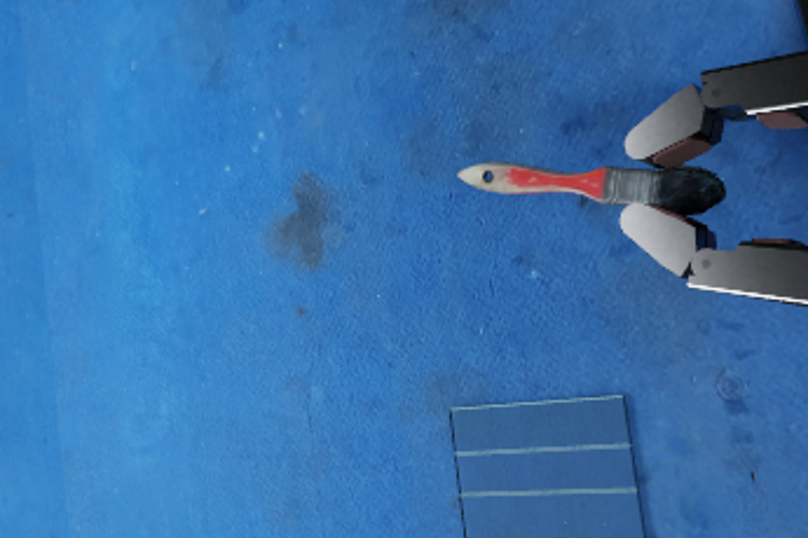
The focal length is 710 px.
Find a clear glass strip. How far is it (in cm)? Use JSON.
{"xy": [614, 473], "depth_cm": 52.2}
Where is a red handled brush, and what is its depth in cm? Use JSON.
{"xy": [682, 195], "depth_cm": 43.6}
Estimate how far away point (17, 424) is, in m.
0.769
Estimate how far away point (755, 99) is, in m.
0.385
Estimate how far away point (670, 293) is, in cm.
52.1
